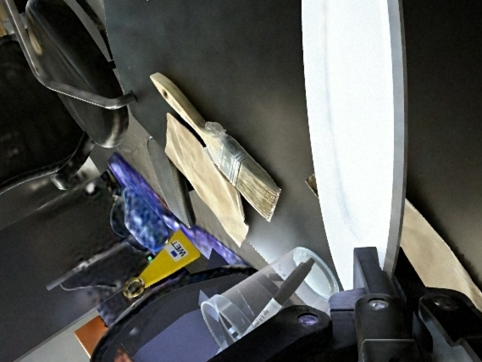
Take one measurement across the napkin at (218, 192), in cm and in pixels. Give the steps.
Real size: about 16.7 cm
Opposite edges: (166, 126), (248, 231)
Size in pixels = sqrt((248 - 166)^2 + (231 - 126)^2) = 133 px
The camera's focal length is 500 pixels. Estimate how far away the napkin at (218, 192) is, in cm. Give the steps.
Distance = focal length * real size / size in pixels = 500 * 16.7 / 133 = 62.8 cm
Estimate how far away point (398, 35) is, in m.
0.119
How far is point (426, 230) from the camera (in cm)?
34.7
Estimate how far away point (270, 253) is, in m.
0.583
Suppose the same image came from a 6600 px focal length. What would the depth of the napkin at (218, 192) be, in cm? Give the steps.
Distance = focal length * real size / size in pixels = 6600 * 16.7 / 133 = 828.7 cm
